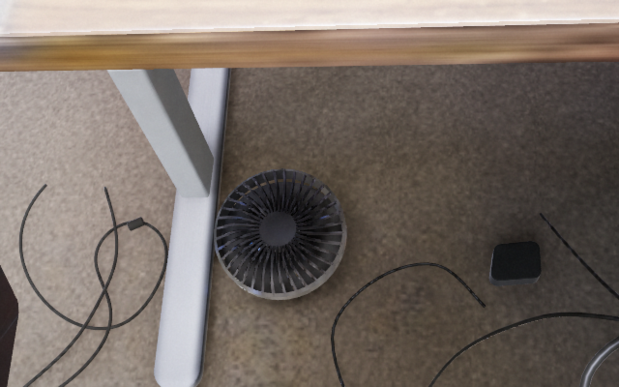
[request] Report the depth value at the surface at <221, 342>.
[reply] Estimated at 112.2 centimeters.
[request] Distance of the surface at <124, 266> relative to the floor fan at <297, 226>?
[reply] Roughly 31.5 centimeters.
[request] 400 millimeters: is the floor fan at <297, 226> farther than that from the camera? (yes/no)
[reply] Yes.
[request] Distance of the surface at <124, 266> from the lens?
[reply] The camera is 120.2 centimeters from the surface at <124, 266>.
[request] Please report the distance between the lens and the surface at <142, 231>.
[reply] Estimated at 122.8 centimeters.
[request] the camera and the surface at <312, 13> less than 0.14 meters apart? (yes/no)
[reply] No.
